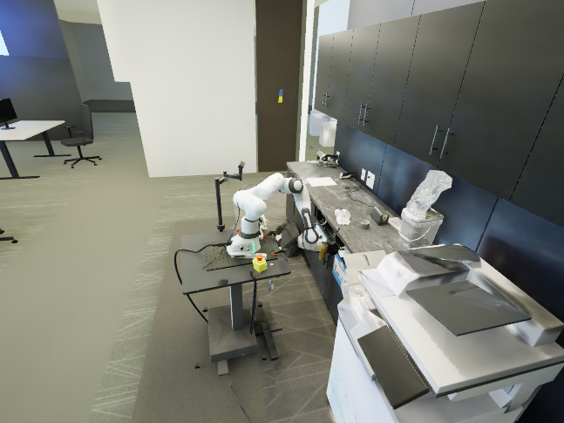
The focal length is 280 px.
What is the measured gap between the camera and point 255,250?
1.885 m

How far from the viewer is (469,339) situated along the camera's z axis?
105.9 cm

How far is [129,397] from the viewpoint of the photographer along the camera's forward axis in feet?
6.260

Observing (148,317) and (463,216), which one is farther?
(148,317)

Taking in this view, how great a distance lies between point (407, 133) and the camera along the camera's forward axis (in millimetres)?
1701

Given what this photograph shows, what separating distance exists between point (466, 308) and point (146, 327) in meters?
2.326

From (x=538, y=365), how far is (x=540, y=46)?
3.792 ft

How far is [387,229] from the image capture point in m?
2.165

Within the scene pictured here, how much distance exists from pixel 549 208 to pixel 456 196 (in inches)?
31.89

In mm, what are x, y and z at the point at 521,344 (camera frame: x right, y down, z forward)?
(919, 509, 1036)

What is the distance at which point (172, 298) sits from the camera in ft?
8.723

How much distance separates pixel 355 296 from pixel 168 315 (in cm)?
175.2

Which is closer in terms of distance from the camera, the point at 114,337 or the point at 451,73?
the point at 451,73

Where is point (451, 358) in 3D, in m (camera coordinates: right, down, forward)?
(0.614, 0.529, 0.989)

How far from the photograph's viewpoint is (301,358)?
2140 millimetres

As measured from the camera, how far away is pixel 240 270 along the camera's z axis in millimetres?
1774

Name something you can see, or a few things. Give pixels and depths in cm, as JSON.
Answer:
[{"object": "clear plastic bucket", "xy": [411, 239], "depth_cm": 188.5}, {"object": "clear plastic bag", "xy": [432, 184], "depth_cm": 183.2}]

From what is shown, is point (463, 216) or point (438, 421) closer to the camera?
point (438, 421)
